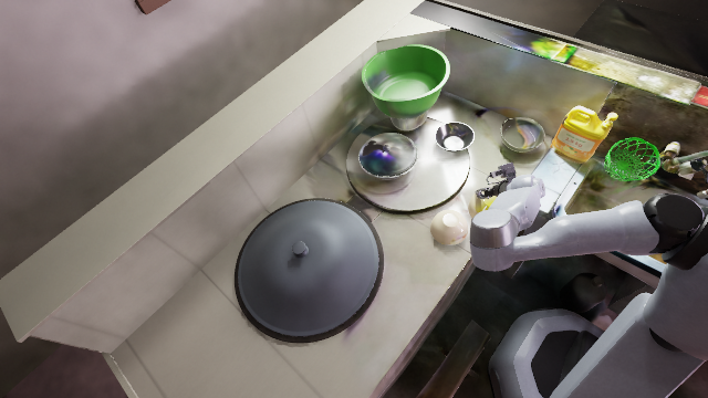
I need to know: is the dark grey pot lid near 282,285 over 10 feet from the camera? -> no
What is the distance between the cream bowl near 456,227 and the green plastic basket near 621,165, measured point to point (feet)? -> 2.1
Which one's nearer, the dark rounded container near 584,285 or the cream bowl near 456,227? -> cream bowl
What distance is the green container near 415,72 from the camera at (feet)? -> 5.2
